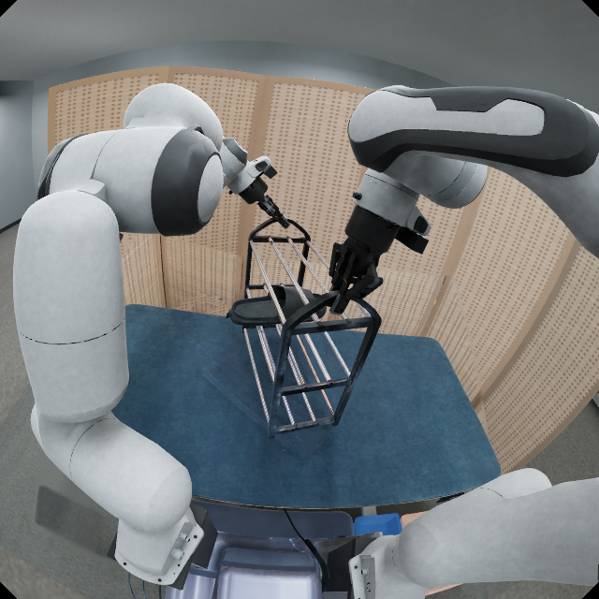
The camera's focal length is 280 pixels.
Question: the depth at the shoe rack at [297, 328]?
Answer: Around 18.6 in.

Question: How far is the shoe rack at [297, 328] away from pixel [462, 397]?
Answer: roughly 31.3 in

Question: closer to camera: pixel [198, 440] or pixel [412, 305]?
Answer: Closer: pixel [198, 440]

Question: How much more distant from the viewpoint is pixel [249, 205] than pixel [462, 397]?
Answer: by 16.7 in

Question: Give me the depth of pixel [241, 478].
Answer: Roughly 22.7 in.

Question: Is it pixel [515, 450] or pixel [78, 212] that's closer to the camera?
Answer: I'd say pixel [78, 212].

